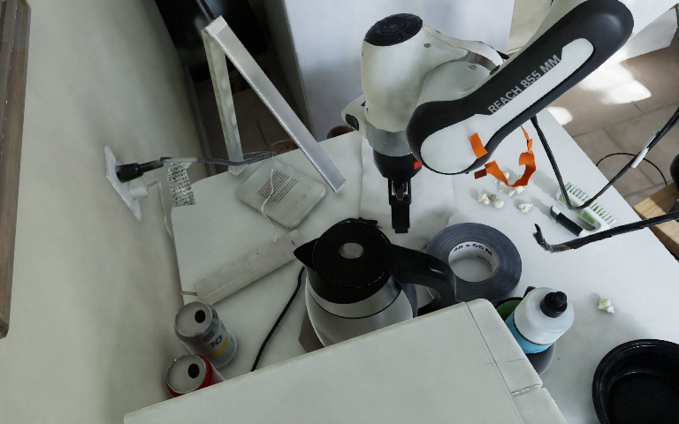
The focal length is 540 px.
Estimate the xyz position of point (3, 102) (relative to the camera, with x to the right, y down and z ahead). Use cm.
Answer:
(-31.5, -10.3, 50.7)

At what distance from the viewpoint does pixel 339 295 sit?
0.69 meters

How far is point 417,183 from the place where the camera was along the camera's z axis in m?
1.02

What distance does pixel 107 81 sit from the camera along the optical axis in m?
0.98

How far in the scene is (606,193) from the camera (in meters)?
0.97

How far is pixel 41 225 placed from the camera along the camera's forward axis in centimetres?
53.3

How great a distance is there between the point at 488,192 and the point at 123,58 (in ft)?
2.73

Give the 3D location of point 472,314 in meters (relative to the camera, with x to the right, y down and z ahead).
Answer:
(0.132, 0.102, 0.536)

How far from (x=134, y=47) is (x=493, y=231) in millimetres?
1019

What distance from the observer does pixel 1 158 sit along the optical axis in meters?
0.47

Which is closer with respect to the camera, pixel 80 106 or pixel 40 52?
pixel 40 52

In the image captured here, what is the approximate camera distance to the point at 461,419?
1.569 feet

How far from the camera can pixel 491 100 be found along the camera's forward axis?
0.55m

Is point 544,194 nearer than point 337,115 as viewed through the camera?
Yes

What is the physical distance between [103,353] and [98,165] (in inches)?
12.03

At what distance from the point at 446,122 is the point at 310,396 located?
0.31 m

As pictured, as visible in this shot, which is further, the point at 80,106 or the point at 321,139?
the point at 321,139
